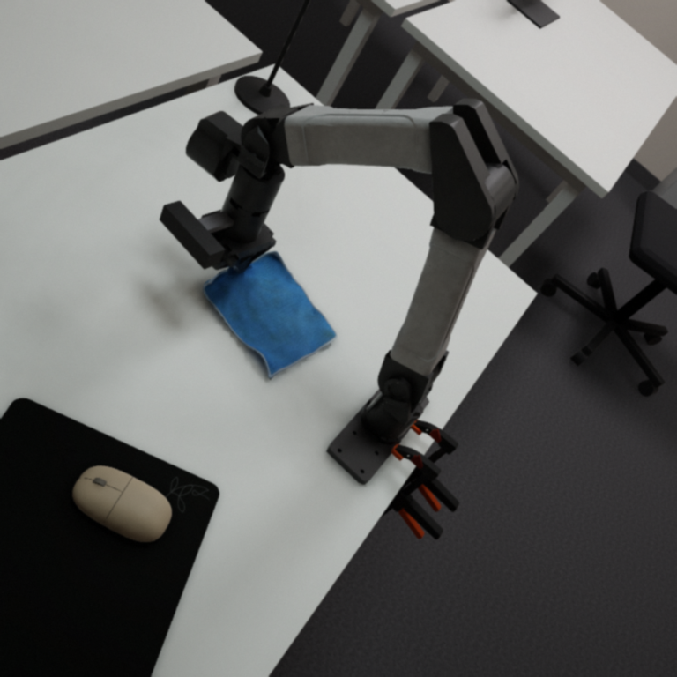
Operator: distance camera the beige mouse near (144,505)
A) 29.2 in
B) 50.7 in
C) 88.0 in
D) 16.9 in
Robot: A)
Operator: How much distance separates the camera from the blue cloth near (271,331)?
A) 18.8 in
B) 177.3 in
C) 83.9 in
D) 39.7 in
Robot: D)
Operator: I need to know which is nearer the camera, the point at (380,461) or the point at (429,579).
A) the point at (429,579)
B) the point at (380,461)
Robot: B)
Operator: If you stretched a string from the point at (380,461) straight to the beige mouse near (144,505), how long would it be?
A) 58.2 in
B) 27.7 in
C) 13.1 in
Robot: C)
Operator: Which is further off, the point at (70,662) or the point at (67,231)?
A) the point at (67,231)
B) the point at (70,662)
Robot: A)
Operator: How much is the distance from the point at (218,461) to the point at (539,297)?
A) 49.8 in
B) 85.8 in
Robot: B)
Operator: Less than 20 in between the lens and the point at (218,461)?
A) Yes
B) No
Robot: B)
